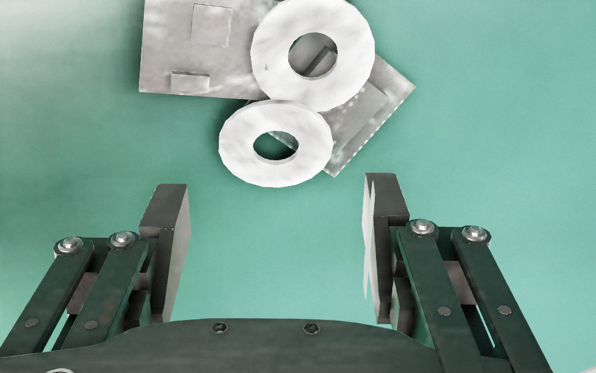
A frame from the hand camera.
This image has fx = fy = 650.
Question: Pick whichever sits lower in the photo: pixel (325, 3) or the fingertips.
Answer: the fingertips

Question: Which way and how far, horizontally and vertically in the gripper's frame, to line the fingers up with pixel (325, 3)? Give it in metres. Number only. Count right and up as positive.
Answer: 0.013, 0.042

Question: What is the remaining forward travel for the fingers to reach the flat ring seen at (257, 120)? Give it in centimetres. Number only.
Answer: 3.3

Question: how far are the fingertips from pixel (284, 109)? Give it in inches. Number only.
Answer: 1.4

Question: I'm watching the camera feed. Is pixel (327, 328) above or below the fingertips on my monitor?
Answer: below

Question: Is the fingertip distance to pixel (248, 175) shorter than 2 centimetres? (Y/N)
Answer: N

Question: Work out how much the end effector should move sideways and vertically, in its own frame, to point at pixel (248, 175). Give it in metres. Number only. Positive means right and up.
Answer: -0.010, -0.012

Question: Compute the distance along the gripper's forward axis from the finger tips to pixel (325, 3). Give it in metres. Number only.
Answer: 0.034

